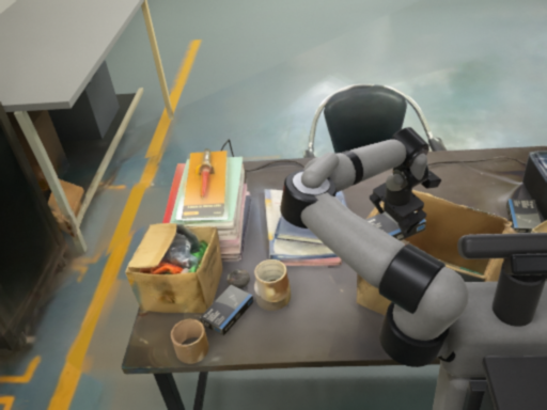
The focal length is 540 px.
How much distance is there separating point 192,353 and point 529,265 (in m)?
0.880

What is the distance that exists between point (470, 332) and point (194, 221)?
920mm

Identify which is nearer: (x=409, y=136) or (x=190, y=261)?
(x=409, y=136)

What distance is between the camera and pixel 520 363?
0.781 metres

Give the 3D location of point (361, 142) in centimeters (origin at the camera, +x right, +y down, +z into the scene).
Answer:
(40.1, -28.4, 246.6)

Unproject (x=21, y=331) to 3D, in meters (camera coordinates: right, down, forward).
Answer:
(-1.116, 0.562, 2.406)

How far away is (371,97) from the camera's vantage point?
2.397 meters

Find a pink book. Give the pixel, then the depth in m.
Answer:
(319, 261), 1.600 m

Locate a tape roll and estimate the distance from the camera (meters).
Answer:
(270,292), 1.423 meters

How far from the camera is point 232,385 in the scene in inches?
86.07

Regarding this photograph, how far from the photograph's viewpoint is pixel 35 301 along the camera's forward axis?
2522mm

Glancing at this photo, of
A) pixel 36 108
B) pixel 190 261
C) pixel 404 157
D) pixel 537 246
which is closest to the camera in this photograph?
pixel 537 246

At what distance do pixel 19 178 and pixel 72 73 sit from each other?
21.41 inches

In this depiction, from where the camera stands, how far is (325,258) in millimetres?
1606

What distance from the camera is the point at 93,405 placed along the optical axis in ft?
7.137

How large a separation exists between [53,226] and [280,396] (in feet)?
4.630

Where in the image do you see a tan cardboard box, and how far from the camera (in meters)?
(196, 284), 1.415 meters

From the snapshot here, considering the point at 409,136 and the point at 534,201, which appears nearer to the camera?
the point at 409,136

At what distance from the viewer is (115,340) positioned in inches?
95.20

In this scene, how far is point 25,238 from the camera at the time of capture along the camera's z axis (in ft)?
8.119
